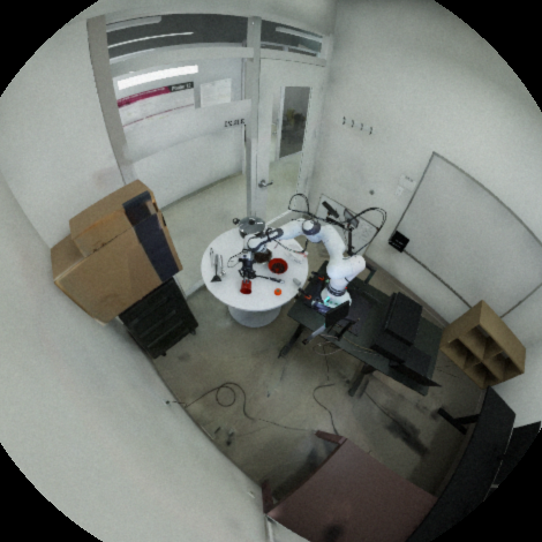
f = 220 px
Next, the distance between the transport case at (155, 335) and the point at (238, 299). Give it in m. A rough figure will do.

0.8 m

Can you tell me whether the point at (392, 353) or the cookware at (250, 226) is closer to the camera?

the point at (392, 353)

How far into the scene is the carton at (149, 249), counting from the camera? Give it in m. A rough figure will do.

1.2 m

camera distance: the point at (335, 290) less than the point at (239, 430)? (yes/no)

yes

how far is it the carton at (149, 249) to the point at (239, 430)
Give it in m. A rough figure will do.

1.7 m

